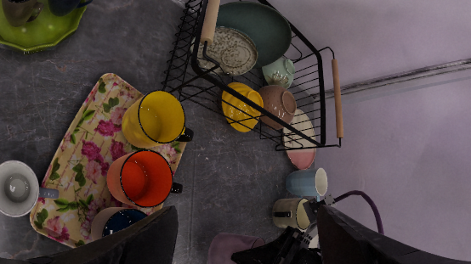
Q1. If the gripper were to line up with the spot at pixel (x=20, y=186), would it shift left or right? Tell me briefly.
A1. Left, that's it.

Q2. I need to know which of the black dish rack seen at (x=203, y=32) and the orange red mug seen at (x=144, y=189) is closer to the gripper fingertips. Tell me briefly.
A2. The black dish rack is nearer.

Q3. Estimate how far the light grey mug seen at (x=11, y=196) sits to the left or right of the gripper tips. Tell me briefly.
A3. Best guess: 34.4 cm to the left.

Q4. Measured only along the gripper's pointing direction, how far away from the fingertips is the light grey mug seen at (x=11, y=196)? Tell me briefly.
A4. Roughly 7.7 cm ahead of the tips.

Q5. How much further along its pointing direction must the tool tip go to reach the level of the spot at pixel (x=100, y=231)? Tell me briefly.
A5. Approx. 7.8 cm.

